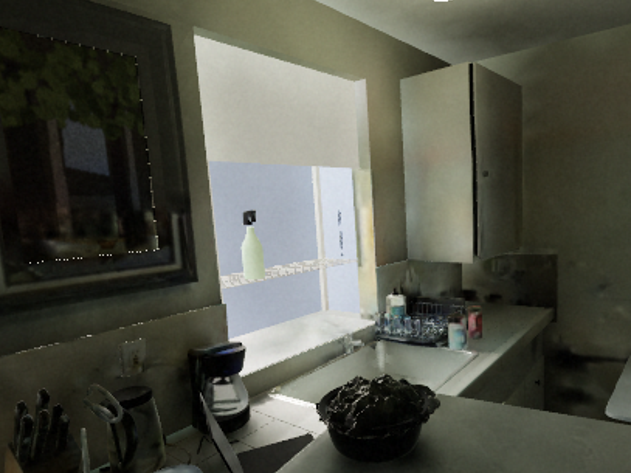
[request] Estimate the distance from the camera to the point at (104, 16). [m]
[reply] ~1.27m
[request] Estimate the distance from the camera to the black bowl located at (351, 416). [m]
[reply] ~0.59m
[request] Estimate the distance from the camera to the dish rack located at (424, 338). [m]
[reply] ~1.93m
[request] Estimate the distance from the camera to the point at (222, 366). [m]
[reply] ~1.33m
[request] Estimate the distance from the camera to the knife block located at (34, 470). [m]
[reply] ~0.96m
